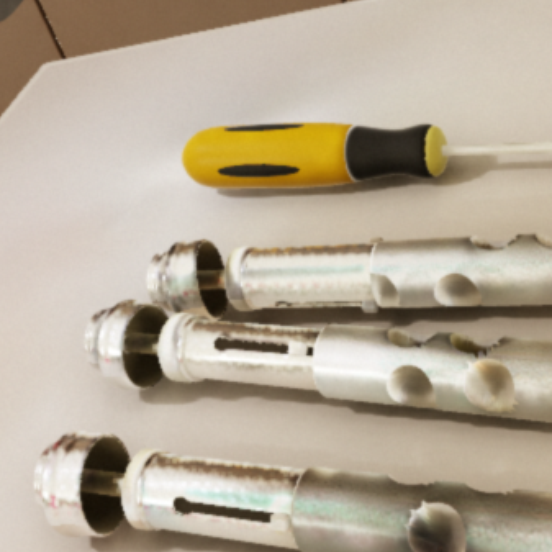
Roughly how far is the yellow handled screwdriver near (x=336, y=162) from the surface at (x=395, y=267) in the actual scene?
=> 65 mm.
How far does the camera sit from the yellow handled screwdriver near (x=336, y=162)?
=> 330 mm.
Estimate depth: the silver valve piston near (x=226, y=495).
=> 232 mm.
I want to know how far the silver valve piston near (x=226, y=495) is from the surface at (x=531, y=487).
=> 61 mm.
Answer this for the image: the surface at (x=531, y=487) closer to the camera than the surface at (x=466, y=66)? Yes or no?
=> Yes.
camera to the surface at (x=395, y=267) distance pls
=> 274 mm.
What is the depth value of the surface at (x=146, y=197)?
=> 375 mm.
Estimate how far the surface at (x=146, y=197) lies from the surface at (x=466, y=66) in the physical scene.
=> 116 mm.
